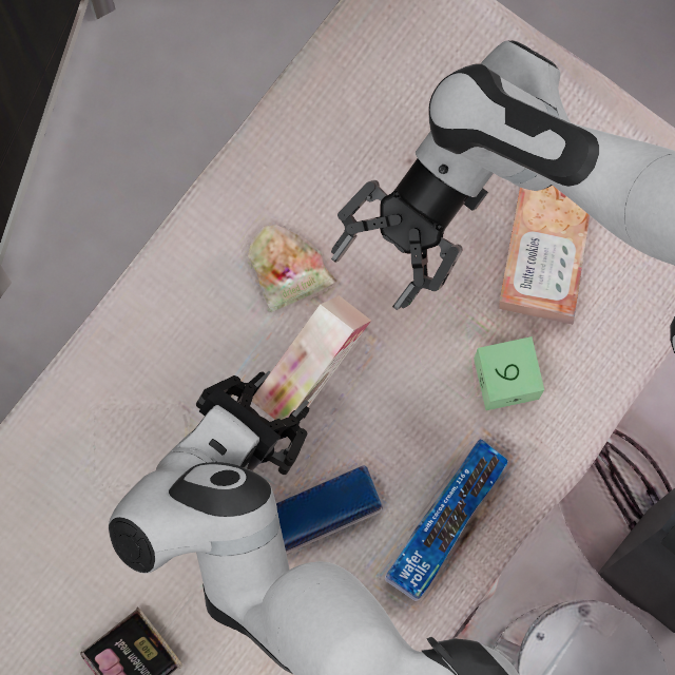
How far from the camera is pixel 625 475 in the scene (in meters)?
3.65

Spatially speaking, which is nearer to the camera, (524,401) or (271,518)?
(271,518)

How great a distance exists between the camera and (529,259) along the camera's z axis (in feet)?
9.62

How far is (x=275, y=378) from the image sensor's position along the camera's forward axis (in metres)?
2.74

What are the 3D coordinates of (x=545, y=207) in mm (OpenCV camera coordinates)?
(263, -164, 2946)

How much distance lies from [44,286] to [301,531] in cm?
98.0

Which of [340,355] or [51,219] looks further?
[51,219]

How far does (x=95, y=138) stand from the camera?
3747 mm

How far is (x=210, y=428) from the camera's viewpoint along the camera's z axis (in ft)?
8.48

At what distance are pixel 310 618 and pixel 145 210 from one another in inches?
61.96

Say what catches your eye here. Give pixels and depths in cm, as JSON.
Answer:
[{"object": "green numbered cube", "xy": [500, 383], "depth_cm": 287.8}, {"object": "blue long cookie package", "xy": [443, 533], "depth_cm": 287.1}, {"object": "dark blue box", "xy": [300, 531], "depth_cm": 287.3}]

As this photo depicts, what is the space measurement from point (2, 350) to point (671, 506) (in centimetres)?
115.7

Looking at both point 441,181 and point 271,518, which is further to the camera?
point 441,181

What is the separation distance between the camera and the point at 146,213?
3725mm

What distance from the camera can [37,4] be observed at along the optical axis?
337.8cm

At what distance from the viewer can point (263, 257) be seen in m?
2.96

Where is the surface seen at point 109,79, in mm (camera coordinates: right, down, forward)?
(-368, -416, 3767)

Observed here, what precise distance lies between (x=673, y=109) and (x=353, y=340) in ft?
3.87
